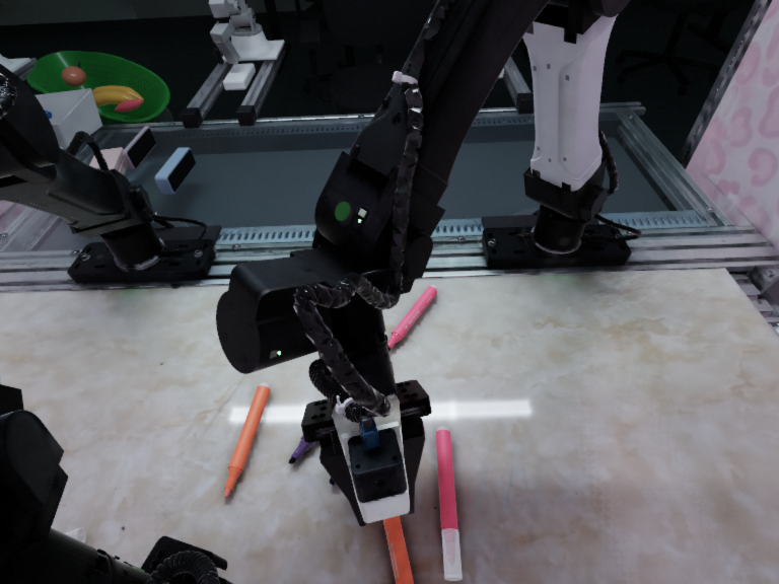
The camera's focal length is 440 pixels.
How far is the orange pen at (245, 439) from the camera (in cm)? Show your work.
Physical span ≈ 12.2 cm
Edges: (225, 497), (266, 383)
Span in the image = √((266 − 225)² + (497 − 383)²) = 121 px
Depth = focal length × physical span / span in the image = 440 × 12.2 / 121 = 44.4 cm
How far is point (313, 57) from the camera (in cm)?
172.7
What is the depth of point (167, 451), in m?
0.462
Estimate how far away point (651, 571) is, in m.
0.370
